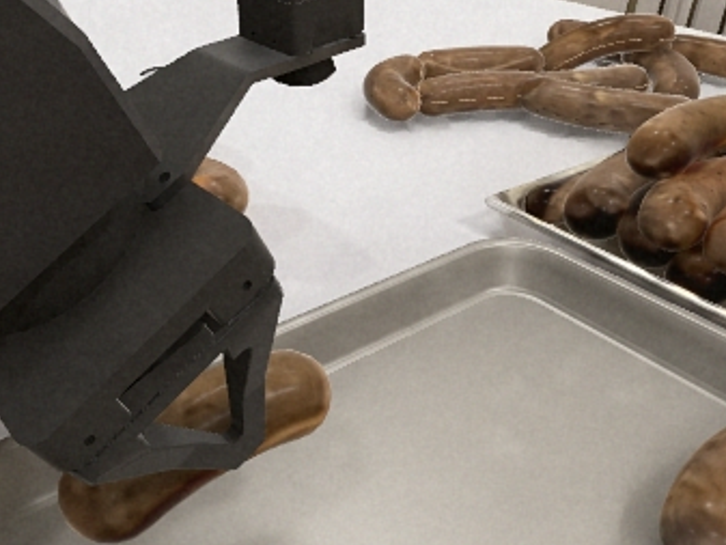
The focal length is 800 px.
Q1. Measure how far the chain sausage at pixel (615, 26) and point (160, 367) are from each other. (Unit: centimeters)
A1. 62.9 centimetres

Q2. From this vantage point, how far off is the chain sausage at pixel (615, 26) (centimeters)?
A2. 70.7 centimetres

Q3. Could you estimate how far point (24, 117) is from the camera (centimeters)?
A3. 13.0 centimetres

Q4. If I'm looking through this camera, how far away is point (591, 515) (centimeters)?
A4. 31.0 centimetres

